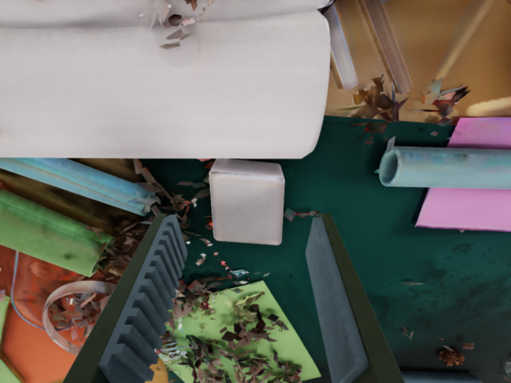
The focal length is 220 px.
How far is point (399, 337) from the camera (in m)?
0.202
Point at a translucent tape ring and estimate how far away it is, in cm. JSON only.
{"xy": [55, 335], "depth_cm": 18.2}
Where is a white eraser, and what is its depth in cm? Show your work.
Location: (248, 190)
Opposite edges: (243, 242), (247, 160)
Span in the image = √((247 - 243)² + (242 - 160)²) = 82 px
Physical span ≈ 4.6 cm
Depth = focal length · physical span / span in the image = 220 · 4.6 / 82 = 12.3 cm
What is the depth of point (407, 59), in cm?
10.9
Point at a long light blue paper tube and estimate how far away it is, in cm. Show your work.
Location: (451, 169)
Opposite edges: (444, 187), (445, 148)
Span in the image = √((445 - 444)² + (187 - 148)²) = 39 px
Physical span ≈ 2.0 cm
Depth = focal length · physical span / span in the image = 220 · 2.0 / 39 = 11.3 cm
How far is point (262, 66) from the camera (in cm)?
7.6
